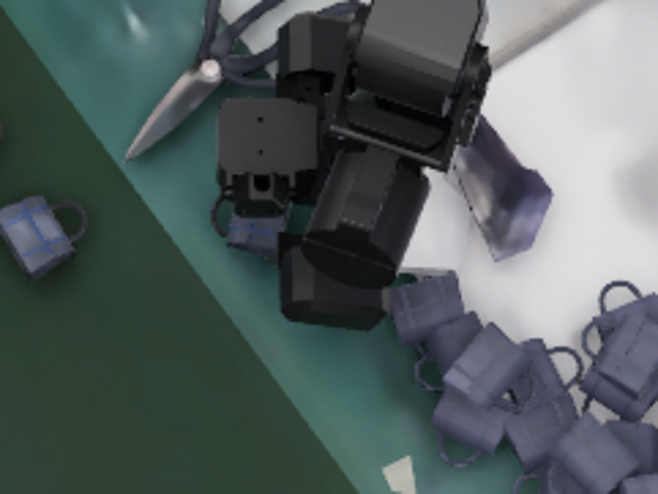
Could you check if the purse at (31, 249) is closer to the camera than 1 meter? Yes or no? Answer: No
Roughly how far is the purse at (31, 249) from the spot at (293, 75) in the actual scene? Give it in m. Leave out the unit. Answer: 0.2
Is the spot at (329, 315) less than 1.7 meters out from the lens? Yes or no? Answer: No
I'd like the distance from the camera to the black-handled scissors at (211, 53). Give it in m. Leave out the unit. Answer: 3.2
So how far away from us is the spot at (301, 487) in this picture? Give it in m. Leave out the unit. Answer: 3.1
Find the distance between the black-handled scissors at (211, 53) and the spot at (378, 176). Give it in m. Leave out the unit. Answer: 0.3
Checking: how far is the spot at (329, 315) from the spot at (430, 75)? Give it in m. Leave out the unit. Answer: 0.2
